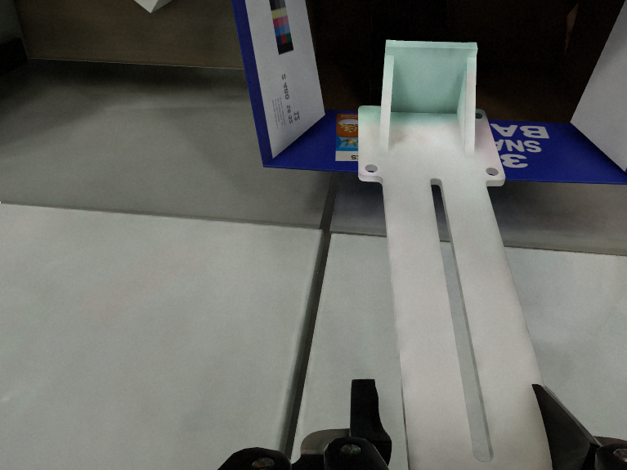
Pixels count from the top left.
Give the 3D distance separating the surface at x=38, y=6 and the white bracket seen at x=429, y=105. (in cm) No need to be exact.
Straight line: 47 centimeters.
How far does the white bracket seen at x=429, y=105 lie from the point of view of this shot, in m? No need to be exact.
It's roughly 0.24 meters from the lens.
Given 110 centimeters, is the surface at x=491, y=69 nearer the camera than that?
Yep
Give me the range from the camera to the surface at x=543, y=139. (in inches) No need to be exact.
Its depth is about 14 inches.
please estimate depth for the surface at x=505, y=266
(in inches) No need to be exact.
I'd estimate 7 inches.
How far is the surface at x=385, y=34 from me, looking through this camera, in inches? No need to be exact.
That's 17 inches.
